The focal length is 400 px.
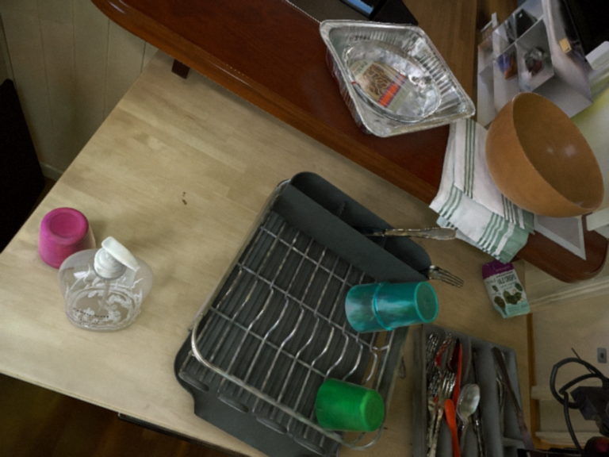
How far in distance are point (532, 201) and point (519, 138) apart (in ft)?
0.761

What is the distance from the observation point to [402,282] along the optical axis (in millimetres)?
751

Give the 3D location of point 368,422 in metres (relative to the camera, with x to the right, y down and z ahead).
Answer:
(0.091, 0.275, 0.570)

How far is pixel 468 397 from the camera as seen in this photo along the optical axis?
79.8cm

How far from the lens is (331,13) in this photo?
199.3cm

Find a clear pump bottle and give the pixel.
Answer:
(98, 309)

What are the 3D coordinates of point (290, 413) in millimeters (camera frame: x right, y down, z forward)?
(-19, 251, 544)

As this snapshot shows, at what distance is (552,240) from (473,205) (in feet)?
0.832

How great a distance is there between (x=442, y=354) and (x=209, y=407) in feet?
1.528

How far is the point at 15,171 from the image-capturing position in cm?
125.7

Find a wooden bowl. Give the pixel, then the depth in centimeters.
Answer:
(538, 151), 94.8 centimeters

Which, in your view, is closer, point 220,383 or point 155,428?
point 220,383

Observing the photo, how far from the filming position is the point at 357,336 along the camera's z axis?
2.354ft

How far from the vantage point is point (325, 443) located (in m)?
0.649

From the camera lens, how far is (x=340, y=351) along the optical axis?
718 millimetres

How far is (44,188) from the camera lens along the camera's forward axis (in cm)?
150.0

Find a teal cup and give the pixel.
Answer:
[386, 312]

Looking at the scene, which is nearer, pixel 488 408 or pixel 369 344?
pixel 369 344

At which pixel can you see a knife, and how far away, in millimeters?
(507, 383), 740 millimeters

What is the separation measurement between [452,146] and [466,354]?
443 millimetres

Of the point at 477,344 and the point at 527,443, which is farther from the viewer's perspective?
the point at 477,344
